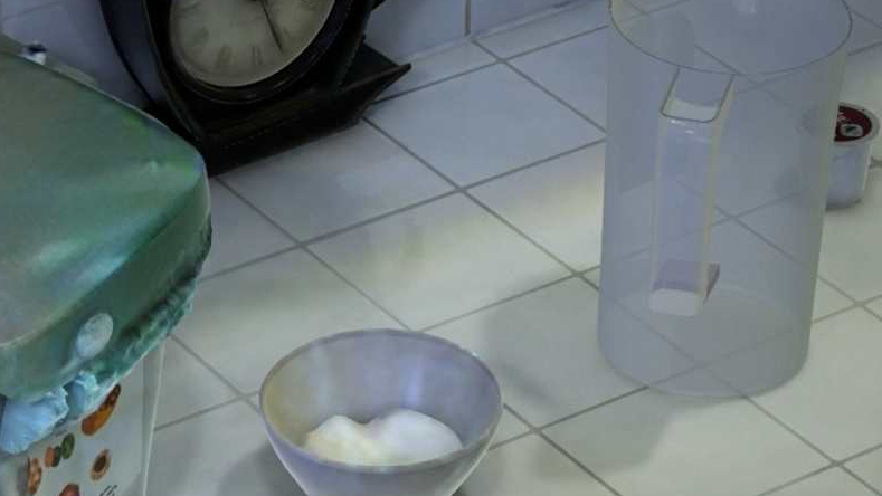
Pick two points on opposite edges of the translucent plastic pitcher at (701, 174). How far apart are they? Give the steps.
True span ≈ 11.6 cm
Opposite edges: (605, 171), (828, 179)
Span in pixels = √((828 − 605)² + (179 − 171)²) = 223 px
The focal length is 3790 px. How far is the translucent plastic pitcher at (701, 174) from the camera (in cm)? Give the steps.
Distance from the camera = focal length × true span ÷ span in pixels = 3790 × 11.6 ÷ 223 = 197.1 cm
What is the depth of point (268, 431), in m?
1.895
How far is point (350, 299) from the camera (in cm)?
210.4
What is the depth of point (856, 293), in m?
2.112
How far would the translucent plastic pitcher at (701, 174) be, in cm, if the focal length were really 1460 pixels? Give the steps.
Distance from the camera = focal length × true span ÷ span in pixels = 1460 × 11.6 ÷ 223 = 75.9 cm
